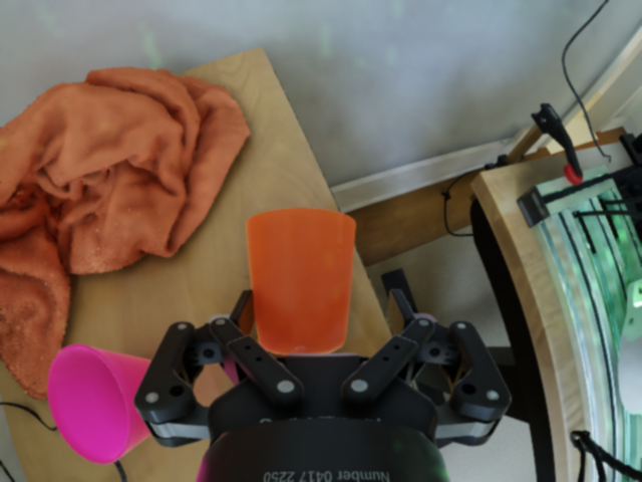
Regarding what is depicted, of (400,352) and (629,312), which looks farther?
(629,312)

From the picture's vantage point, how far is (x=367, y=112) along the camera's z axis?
636mm

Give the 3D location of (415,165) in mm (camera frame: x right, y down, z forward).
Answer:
(337, -269, 973)

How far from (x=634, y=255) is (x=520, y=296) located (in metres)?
0.20

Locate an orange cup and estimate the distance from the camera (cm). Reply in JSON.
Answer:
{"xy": [283, 253], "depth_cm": 16.3}

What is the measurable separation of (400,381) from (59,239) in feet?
1.04

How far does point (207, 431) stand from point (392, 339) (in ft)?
0.27

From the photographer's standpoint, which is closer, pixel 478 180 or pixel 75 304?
pixel 75 304

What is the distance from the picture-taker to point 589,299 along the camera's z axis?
0.21m

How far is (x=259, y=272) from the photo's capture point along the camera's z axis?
170 mm

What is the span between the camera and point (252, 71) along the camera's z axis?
31.3 centimetres

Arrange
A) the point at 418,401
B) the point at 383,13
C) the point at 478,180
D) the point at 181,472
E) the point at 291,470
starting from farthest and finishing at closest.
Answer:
1. the point at 383,13
2. the point at 478,180
3. the point at 181,472
4. the point at 418,401
5. the point at 291,470

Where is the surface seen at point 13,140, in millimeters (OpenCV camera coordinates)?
(-256, -84, 133)

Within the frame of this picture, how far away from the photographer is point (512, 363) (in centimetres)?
34.2

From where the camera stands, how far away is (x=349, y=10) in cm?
36.1

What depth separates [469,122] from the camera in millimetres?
823

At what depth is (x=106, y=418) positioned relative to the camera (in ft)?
0.49

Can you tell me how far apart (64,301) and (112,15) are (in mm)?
347
